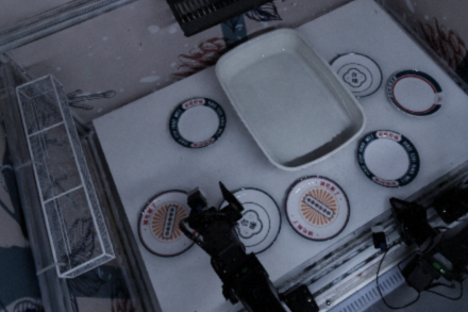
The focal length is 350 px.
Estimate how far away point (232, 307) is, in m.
0.88
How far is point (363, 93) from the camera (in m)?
1.15
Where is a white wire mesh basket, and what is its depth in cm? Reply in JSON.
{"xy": [53, 250], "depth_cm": 60.7}
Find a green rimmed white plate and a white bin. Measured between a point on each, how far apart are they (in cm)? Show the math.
Green rimmed white plate: at (391, 168), depth ≈ 103.4 cm
White bin: at (295, 116), depth ≈ 112.5 cm
Difference across the image ≈ 31.3 cm
Depth difference = 112.5 - 103.4 = 9.1 cm
Distance = sqrt(difference across the image^2 + depth difference^2) = sqrt(31.3^2 + 9.1^2) = 32.6 cm
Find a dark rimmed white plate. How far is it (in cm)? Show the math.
Position in the image: (418, 97)
Opposite edges: (387, 93), (444, 93)
Span in pixels = 444 - 387 = 57 px
Physical span ≈ 18.2 cm
Depth = focal length * physical span / span in pixels = 350 * 18.2 / 57 = 111.8 cm
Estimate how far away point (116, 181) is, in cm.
104.4
